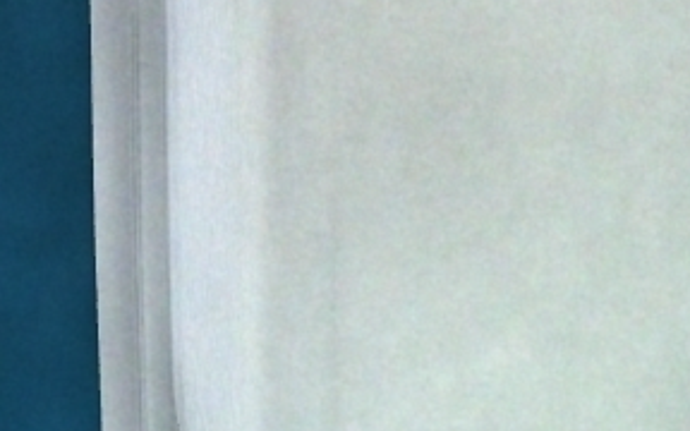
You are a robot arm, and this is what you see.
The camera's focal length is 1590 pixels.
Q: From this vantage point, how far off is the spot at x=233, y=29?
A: 20 cm.
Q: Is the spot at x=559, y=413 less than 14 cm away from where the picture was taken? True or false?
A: False.
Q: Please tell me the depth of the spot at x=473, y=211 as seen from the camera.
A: 20 cm.
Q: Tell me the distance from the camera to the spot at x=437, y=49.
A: 20 cm.
